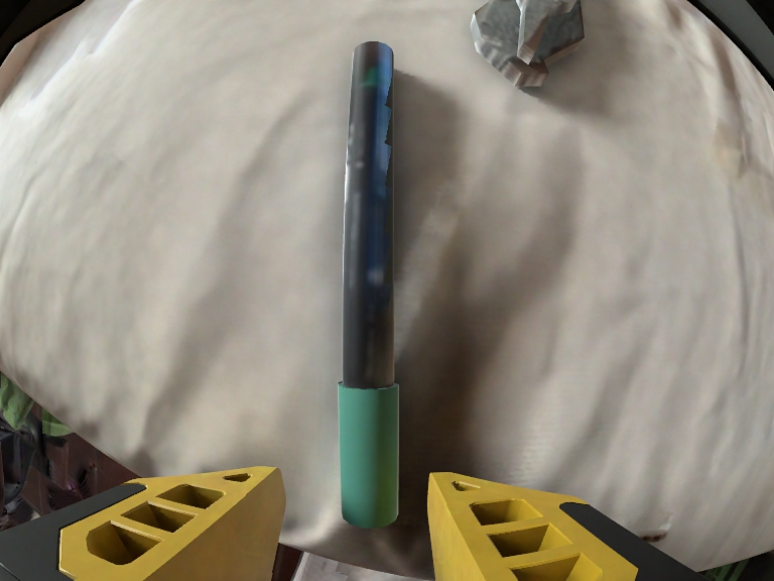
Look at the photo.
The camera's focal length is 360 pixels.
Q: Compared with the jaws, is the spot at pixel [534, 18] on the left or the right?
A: right
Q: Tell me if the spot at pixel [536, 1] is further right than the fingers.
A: yes
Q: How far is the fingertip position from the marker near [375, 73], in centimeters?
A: about 11.2 cm
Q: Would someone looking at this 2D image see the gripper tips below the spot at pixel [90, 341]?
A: yes
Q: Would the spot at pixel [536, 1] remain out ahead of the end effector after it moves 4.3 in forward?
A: no
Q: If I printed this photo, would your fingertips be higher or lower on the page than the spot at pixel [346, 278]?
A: lower
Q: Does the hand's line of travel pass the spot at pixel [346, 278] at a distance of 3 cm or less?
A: no
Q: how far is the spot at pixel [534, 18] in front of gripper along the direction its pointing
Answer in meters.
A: about 0.040 m
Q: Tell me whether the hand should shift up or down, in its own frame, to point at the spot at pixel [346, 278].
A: up
